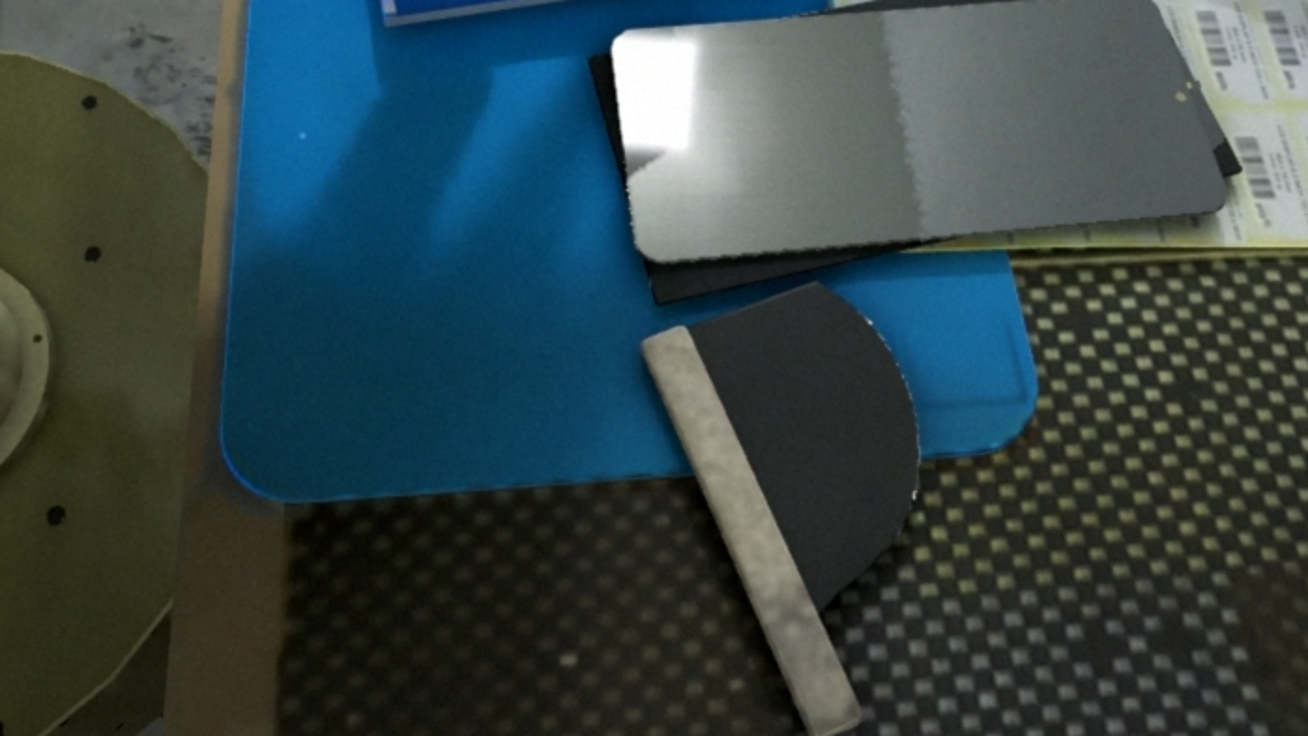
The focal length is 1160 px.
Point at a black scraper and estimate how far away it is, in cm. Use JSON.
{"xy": [818, 375], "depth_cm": 29.7}
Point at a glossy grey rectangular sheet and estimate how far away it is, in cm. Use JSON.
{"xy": [871, 81], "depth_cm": 33.3}
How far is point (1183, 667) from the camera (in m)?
0.278
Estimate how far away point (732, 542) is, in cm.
27.8
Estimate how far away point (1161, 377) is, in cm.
30.9
